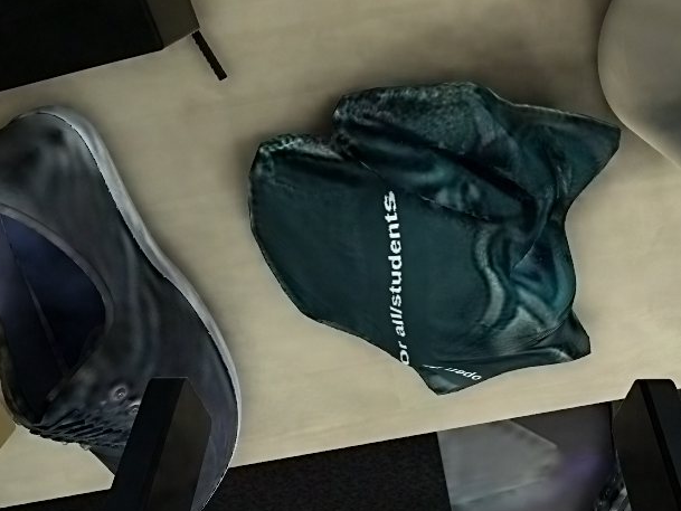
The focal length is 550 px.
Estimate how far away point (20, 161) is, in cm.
21.2
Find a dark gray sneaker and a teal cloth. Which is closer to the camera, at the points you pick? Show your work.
Dark gray sneaker: at (40, 224), depth ≈ 20.8 cm
Teal cloth: at (366, 214), depth ≈ 23.2 cm
Depths: 20.8 < 23.2
Closer to the camera: dark gray sneaker
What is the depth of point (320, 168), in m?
0.236
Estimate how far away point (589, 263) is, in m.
0.308
